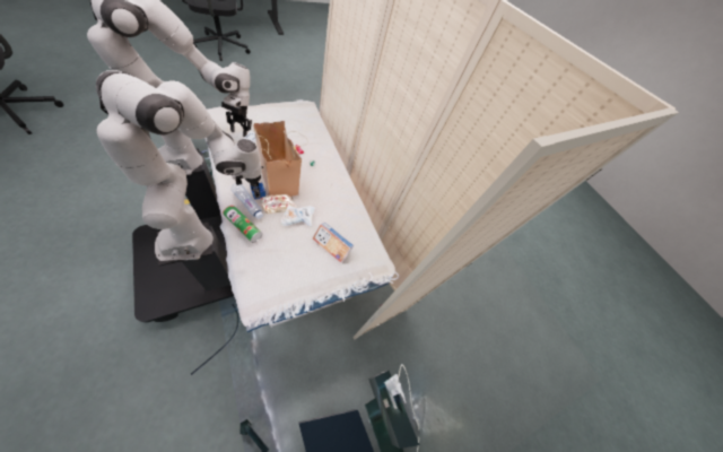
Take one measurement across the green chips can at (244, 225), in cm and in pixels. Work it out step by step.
Physical size ≈ 21.0 cm
Opposite edges: (227, 207), (258, 239)
Size in the image = √((258 - 227)² + (239 - 207)²) = 45 px
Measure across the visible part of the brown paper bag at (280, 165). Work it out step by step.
Physical size ≈ 36.7 cm
Opposite edges: (273, 122), (286, 194)
Size in the image = √((286 - 273)² + (194 - 122)²) = 73 px
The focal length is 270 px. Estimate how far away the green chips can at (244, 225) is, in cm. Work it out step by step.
Depth = focal length × physical size / size in the image = 270 × 21.0 / 45 = 126.0 cm
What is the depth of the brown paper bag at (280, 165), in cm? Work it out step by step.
Depth = focal length × physical size / size in the image = 270 × 36.7 / 73 = 135.7 cm
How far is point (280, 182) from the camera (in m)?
1.331
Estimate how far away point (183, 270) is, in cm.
168.1
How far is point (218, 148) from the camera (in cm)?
106.6
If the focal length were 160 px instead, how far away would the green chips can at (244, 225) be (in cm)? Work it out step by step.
Depth = focal length × physical size / size in the image = 160 × 21.0 / 45 = 74.7 cm
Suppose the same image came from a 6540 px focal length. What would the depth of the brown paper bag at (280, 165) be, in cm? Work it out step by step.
Depth = focal length × physical size / size in the image = 6540 × 36.7 / 73 = 3287.9 cm
